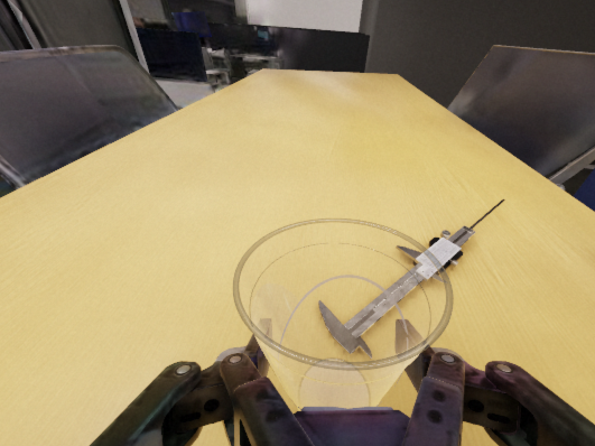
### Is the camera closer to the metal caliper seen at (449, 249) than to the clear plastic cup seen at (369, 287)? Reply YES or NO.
NO.

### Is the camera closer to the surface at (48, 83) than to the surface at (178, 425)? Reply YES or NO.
NO.

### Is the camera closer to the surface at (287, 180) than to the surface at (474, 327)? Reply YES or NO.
NO.

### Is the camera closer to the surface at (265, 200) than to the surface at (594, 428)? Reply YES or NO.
NO.

